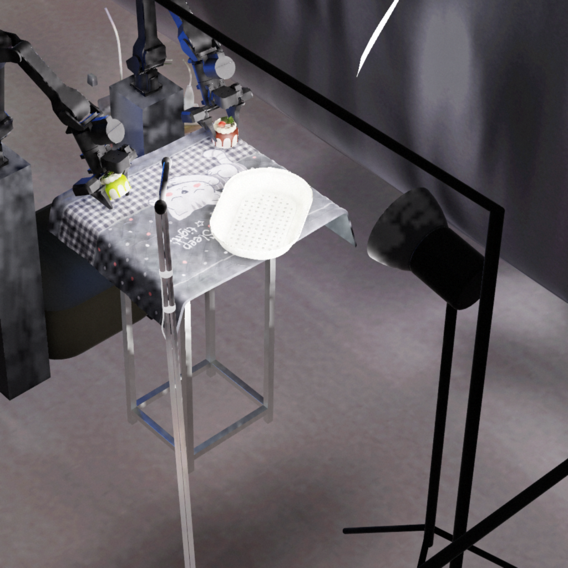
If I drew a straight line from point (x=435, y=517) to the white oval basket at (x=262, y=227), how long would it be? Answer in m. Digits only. 0.81
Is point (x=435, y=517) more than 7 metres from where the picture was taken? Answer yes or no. no
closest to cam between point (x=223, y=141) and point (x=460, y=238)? point (x=460, y=238)
